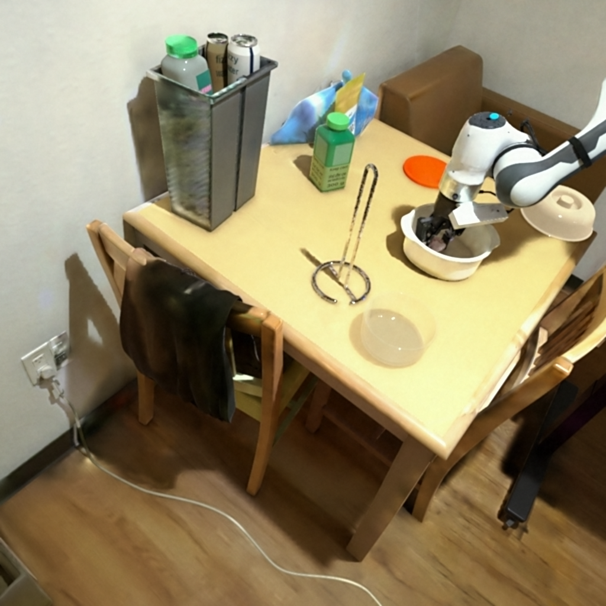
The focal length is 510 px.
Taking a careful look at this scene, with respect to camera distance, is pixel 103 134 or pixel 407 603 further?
pixel 407 603

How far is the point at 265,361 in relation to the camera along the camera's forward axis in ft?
3.480

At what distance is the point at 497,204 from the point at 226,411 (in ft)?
2.459

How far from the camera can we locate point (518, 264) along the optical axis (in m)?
1.302

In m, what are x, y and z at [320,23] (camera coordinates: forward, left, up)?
(1.445, -0.049, 0.785)

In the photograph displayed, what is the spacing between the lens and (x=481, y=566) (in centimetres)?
155.5

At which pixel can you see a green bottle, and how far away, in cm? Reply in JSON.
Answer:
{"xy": [330, 159], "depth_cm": 131.6}

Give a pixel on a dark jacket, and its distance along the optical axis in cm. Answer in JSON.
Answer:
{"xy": [179, 329], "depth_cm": 100.3}

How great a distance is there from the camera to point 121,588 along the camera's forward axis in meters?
1.396

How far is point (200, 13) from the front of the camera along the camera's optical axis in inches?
43.32

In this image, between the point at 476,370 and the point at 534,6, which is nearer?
the point at 476,370

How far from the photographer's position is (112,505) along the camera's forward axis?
153.6 centimetres

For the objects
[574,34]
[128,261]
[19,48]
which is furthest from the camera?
[574,34]

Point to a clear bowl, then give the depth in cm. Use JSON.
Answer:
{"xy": [402, 323], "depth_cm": 111.0}

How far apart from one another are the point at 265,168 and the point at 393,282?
0.512m

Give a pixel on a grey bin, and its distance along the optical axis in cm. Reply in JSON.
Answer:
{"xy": [219, 186], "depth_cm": 115.4}

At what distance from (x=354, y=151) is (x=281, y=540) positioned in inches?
46.76

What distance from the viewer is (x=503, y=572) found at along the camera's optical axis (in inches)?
61.11

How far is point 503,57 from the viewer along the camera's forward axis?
2.072 metres

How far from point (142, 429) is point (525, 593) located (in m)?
1.281

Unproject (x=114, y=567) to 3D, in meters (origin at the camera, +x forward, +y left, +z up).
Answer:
(1.428, 0.524, -0.735)
